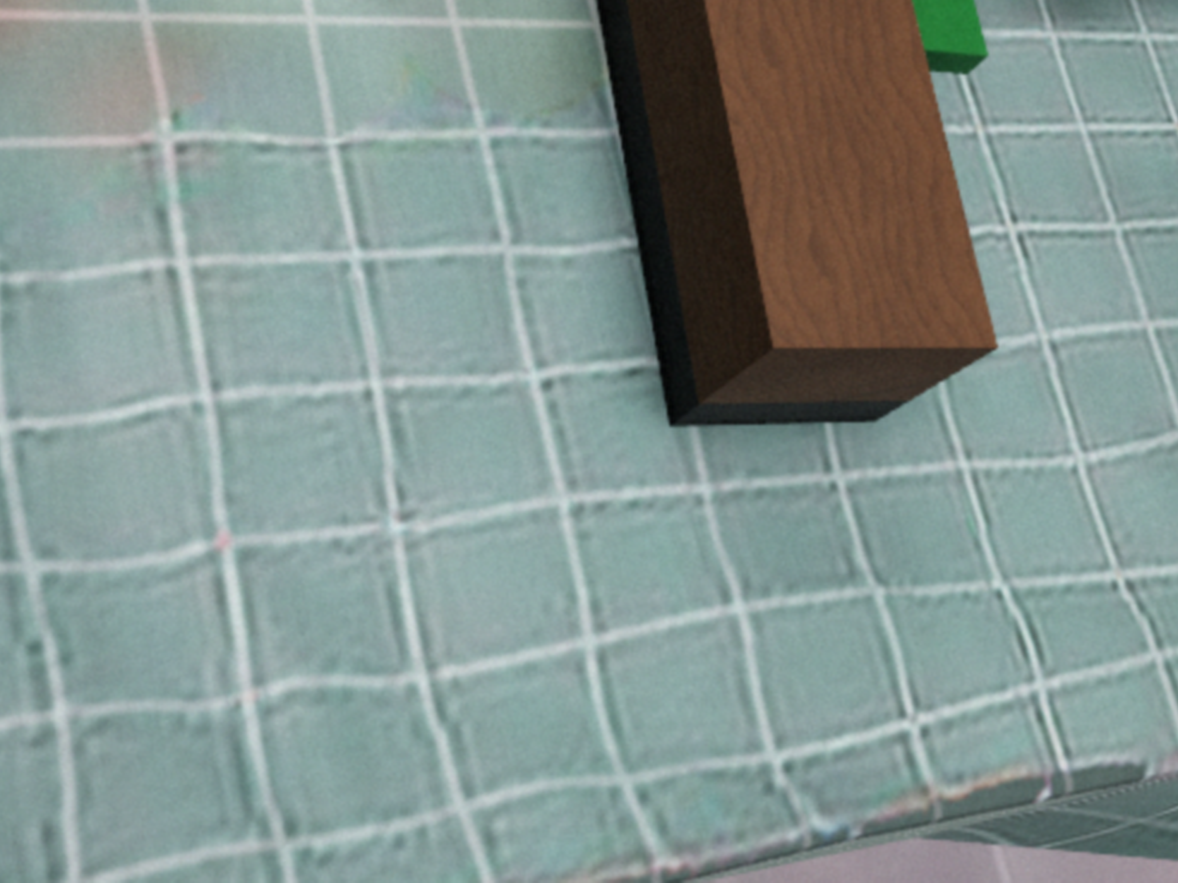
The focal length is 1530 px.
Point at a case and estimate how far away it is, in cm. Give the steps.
Location: (838, 195)
Edges: (621, 151), (935, 98)
Size in pixels = sqrt((935 - 621)**2 + (151 - 98)**2) = 318 px
Real size ~ 9.5 cm
Depth = focal length * real size / size in pixels = 1530 * 9.5 / 318 = 45.7 cm
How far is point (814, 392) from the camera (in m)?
0.437
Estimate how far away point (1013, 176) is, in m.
0.538
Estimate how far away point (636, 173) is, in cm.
46.8
